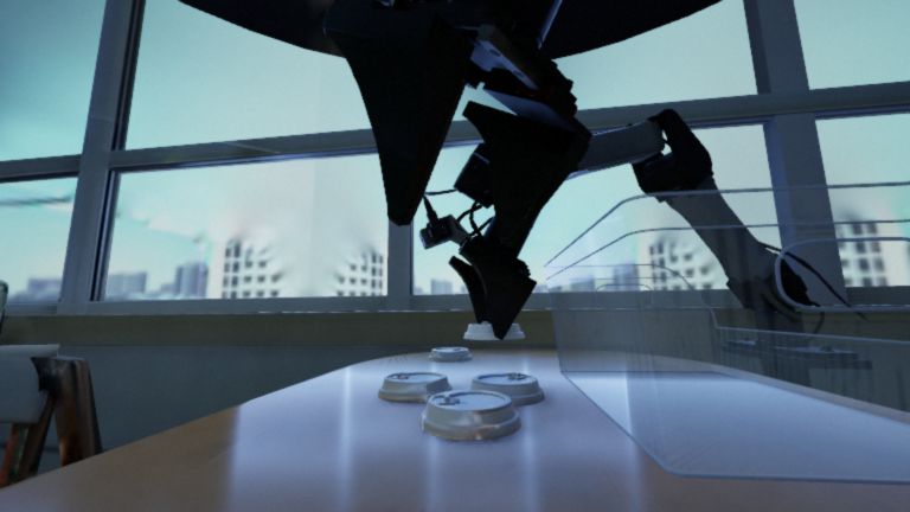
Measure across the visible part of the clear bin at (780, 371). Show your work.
Real span ≈ 15.5 cm
Opposite edges: (726, 188), (726, 478)
Apparent span = 478 - 188 = 290 px
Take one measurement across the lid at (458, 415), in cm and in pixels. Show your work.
Real span ≈ 7.7 cm
Opposite edges: (420, 415), (518, 415)
Apparent span = 518 - 420 = 98 px
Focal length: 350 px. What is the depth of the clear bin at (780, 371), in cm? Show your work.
Distance = focal length · real span / apparent span = 350 · 15.5 / 290 = 18.7 cm
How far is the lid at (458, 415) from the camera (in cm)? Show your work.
Distance = focal length · real span / apparent span = 350 · 7.7 / 98 = 27.5 cm
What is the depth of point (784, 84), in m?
1.042
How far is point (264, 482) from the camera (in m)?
0.187
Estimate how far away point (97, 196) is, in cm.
133.7
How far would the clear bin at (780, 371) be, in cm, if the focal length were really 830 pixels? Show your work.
Distance = focal length · real span / apparent span = 830 · 15.5 / 290 = 44.4 cm
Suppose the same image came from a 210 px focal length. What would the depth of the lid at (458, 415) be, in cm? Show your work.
Distance = focal length · real span / apparent span = 210 · 7.7 / 98 = 16.5 cm
